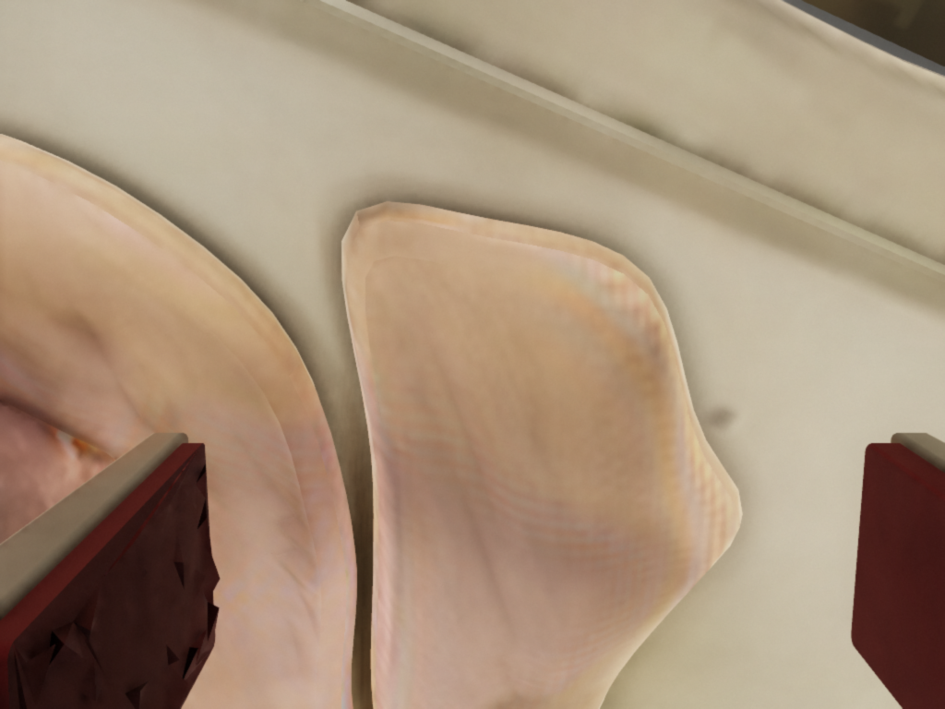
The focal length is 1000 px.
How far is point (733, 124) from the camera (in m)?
0.137
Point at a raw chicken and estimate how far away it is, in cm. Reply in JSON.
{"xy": [508, 479], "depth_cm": 13.0}
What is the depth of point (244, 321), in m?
0.131
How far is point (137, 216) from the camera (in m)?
0.126
